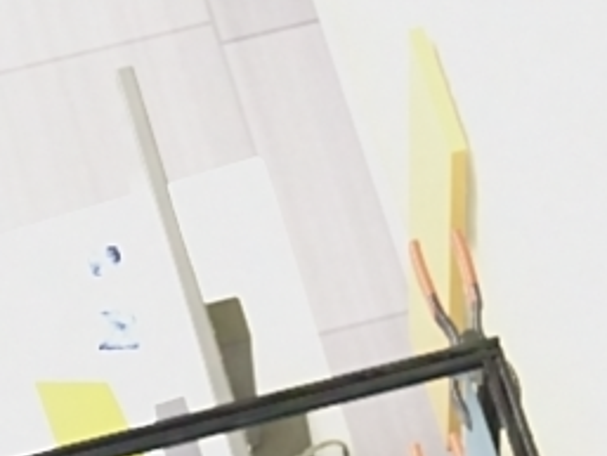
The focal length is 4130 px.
**Depth check: which is nearer the camera, the screen at (223, 353) or the spot at (461, 428)? Tell me briefly.**
The screen at (223, 353), it seems.

**Checking: how far is the spot at (478, 268) from my camera right now (m)? No need to be exact. Tell me briefly.**
Close to 5.1 m.

**Length of the straight line joining the spot at (461, 428) and the screen at (223, 353) (m)? No need to be exact. Tell me briefly.**
Best guess: 1.0 m.

**Between the spot at (478, 268) and the spot at (544, 206), what's the distance (m)? No need to be exact. Tell me briefly.**
Straight line: 0.6 m.

